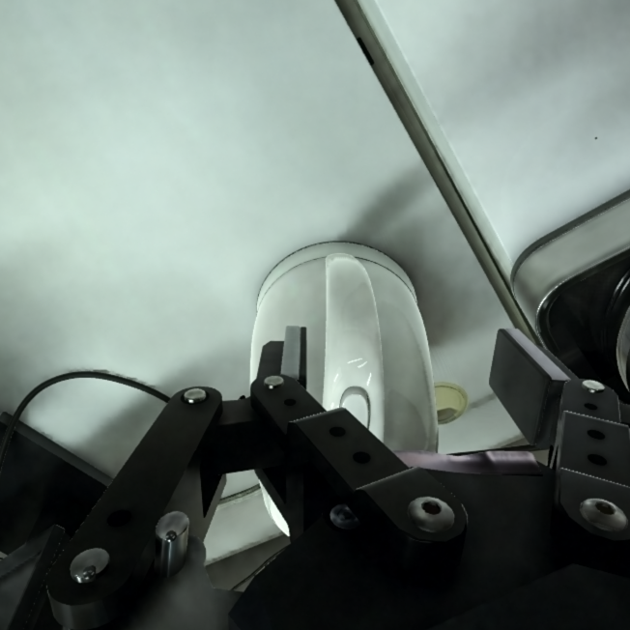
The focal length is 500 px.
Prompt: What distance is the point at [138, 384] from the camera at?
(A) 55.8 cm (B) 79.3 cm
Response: (A)

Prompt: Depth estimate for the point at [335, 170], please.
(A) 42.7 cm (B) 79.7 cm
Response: (A)

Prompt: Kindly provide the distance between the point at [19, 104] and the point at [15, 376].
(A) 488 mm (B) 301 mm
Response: (B)

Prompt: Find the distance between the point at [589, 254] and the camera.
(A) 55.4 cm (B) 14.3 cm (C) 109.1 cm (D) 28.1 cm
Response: (D)

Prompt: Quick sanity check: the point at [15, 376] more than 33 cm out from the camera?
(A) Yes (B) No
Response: (A)

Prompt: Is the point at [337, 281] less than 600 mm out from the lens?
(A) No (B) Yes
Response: (B)

